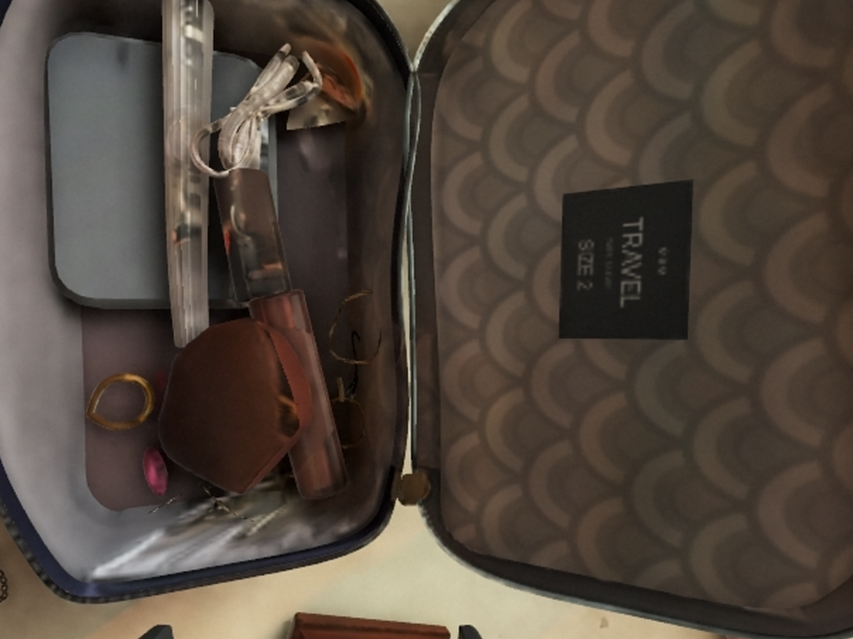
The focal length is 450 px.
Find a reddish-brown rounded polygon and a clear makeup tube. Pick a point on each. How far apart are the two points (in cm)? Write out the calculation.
Reddish-brown rounded polygon: pixel (236, 426), depth ≈ 14.5 cm
Clear makeup tube: pixel (184, 34), depth ≈ 14.5 cm
Difference in the image plane ≈ 12.6 cm
Depth difference = 14.5 − 14.5 = 0.0 cm
Total distance = √(difference in the image plane² + depth difference²) = √(12.6² + 0.0²) = 12.6 cm
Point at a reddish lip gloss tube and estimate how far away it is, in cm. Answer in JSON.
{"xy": [324, 452], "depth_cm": 16.8}
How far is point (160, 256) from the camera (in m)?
0.157
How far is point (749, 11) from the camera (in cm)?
11.7
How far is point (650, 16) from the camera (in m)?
0.127
